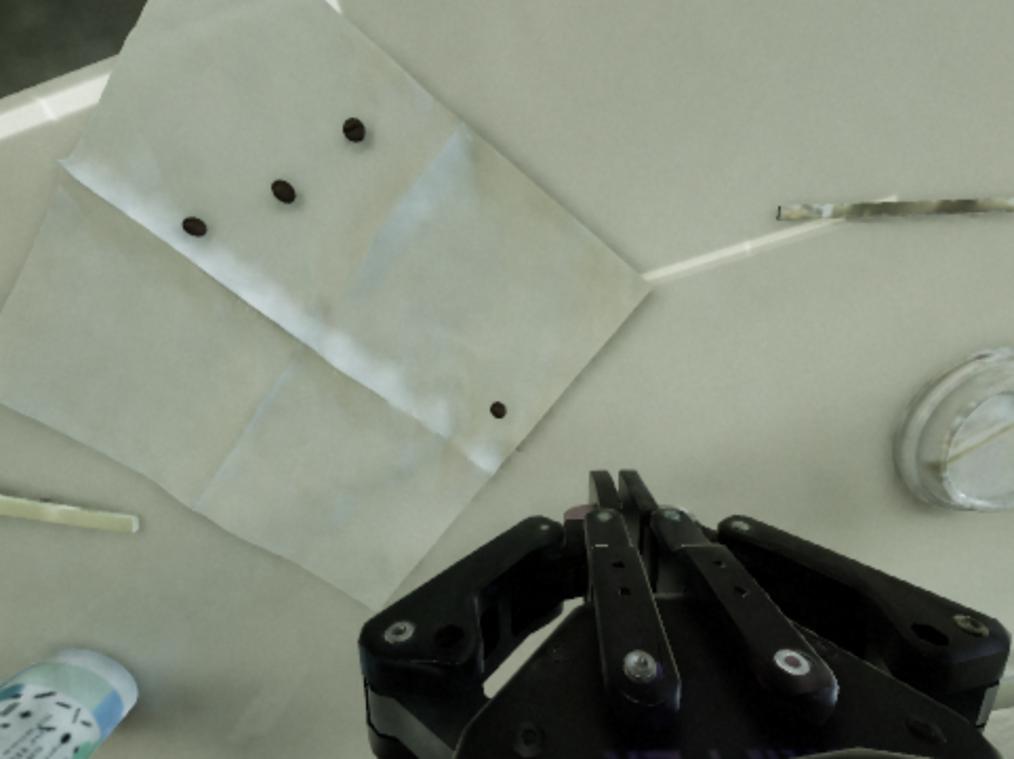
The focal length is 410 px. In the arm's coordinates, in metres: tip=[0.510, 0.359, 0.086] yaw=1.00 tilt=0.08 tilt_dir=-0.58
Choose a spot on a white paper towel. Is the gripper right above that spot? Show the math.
White paper towel: pixel (398, 318)
Where the gripper would land: (594, 435)
Gap right in the image ≈ -0.099 m
Gap up in the image ≈ 0.062 m
Image right, in the arm's axes = (cos(yaw), sin(yaw)) = (cos(1.00), sin(1.00)) = (0.540, 0.841)
Image up, in the arm's axes = (-sin(yaw), cos(yaw)) = (-0.841, 0.540)
Move = gap right × image right + gap up × image up = -0.099 × (0.540, 0.841) + 0.062 × (-0.841, 0.540) = (-0.106, -0.050) m
Goal = tip + move = (0.510, 0.359) + (-0.106, -0.050) = (0.404, 0.309) m
Length of the move = √((-0.106)² + (-0.050)²) = 0.117 m
Lined up (within 0.02 m)? 0.117 ≥ 0.02, so no
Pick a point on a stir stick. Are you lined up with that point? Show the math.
Stir stick: pixel (823, 209)
Where the gripper would land: (594, 435)
Gap right in the image ≈ 0.101 m
Gap up in the image ≈ 0.116 m
Image right, in the arm's axes = (cos(yaw), sin(yaw)) = (cos(1.00), sin(1.00)) = (0.540, 0.841)
Image up, in the arm's axes = (-sin(yaw), cos(yaw)) = (-0.841, 0.540)
Move = gap right × image right + gap up × image up = 0.101 × (0.540, 0.841) + 0.116 × (-0.841, 0.540) = (-0.043, 0.148) m
Goal = tip + move = (0.510, 0.359) + (-0.043, 0.148) = (0.467, 0.507) m
Length of the move = √((-0.043)² + 0.148²) = 0.154 m
Lined up (within 0.02 m)? 0.154 ≥ 0.02, so no
